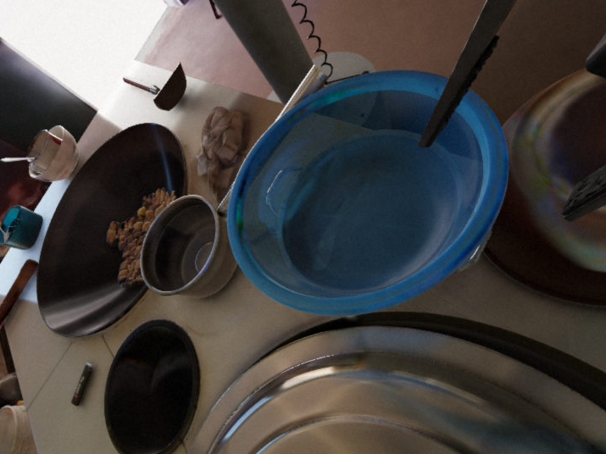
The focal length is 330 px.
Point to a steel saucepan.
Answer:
(191, 262)

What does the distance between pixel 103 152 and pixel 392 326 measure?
935 millimetres

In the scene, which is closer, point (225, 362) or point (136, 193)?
point (225, 362)

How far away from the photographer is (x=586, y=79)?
323 mm

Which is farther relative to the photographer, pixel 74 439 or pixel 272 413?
pixel 74 439

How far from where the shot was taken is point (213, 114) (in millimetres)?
688

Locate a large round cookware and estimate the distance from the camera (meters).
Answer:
(441, 318), 0.380 meters

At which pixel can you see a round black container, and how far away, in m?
(152,400), 0.616 m

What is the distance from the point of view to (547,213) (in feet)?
0.968

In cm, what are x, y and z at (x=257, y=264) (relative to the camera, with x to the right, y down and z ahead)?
(-5.4, 4.3, 35.4)

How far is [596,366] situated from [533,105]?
0.243 meters

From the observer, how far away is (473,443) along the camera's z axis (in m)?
0.294

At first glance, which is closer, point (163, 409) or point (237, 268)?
point (237, 268)

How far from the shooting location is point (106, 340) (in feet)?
1.994

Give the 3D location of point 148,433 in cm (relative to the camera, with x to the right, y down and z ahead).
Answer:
(-30.1, 39.9, 55.4)

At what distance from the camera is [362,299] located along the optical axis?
0.924 ft

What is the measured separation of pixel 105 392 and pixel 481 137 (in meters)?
0.702

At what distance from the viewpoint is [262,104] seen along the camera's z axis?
67.6 cm

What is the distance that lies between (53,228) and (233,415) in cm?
85.3

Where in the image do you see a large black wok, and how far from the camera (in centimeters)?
(67, 258), 87.1 centimeters

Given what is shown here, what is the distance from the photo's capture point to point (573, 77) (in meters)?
0.328

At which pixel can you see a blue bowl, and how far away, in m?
(442,202), 0.390 m
